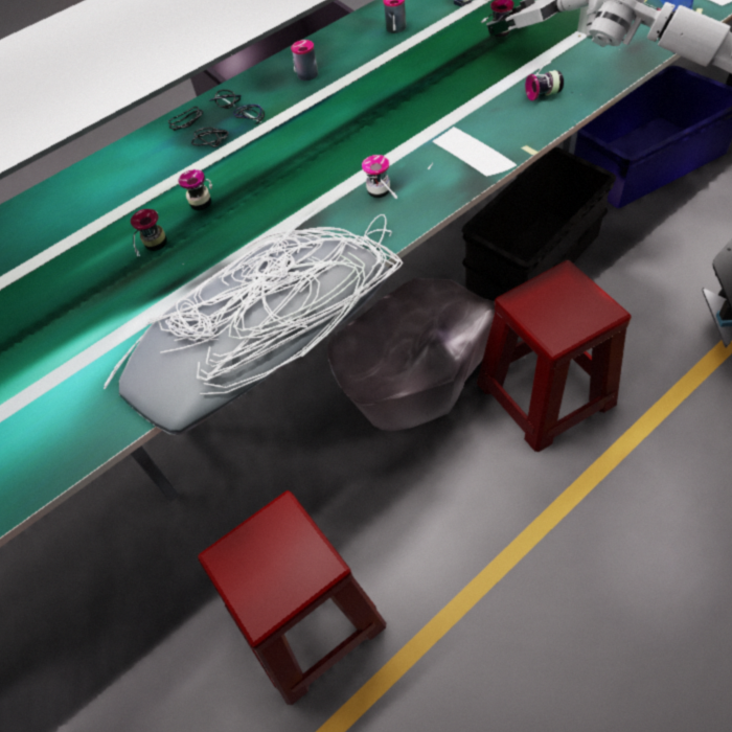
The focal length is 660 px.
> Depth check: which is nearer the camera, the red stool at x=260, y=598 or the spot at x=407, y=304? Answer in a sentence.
From the camera's viewpoint, the closer of the red stool at x=260, y=598 and the spot at x=407, y=304 is the red stool at x=260, y=598.
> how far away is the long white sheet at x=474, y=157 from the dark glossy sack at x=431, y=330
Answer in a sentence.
The actual distance between the dark glossy sack at x=431, y=330 and the long white sheet at x=474, y=157 is close to 0.54 m.
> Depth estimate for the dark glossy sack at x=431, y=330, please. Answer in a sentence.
From the viewpoint of this photo, the dark glossy sack at x=431, y=330 is 2.13 m away.
